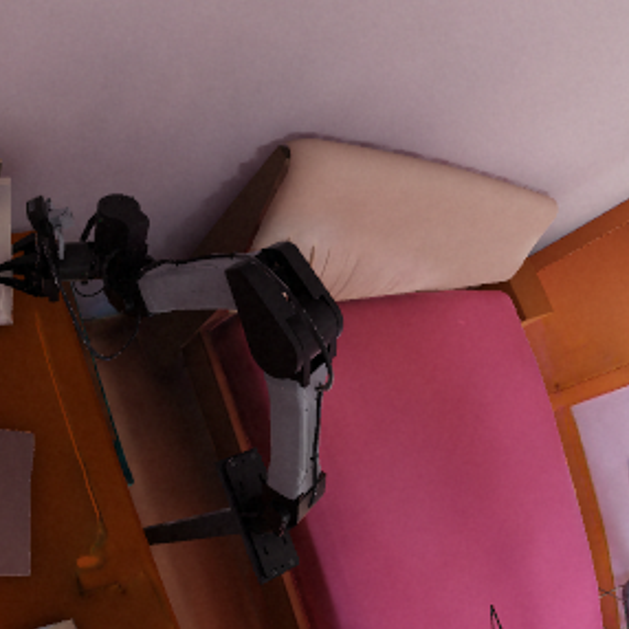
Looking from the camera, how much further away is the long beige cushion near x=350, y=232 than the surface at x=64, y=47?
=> 645 millimetres
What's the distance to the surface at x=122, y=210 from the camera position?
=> 610 millimetres
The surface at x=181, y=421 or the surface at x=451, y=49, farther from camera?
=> the surface at x=181, y=421
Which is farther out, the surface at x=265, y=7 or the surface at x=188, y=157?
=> the surface at x=188, y=157
